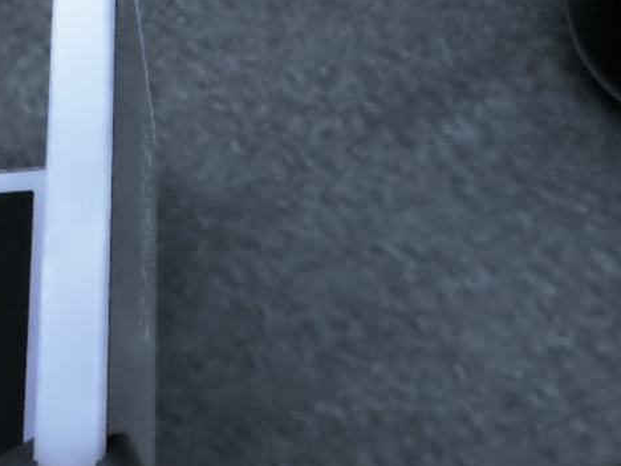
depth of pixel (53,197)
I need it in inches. 4.0 inches.
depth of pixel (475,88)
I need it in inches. 9.4 inches.
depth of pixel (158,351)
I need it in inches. 8.7 inches.
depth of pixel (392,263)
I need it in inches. 8.9 inches.
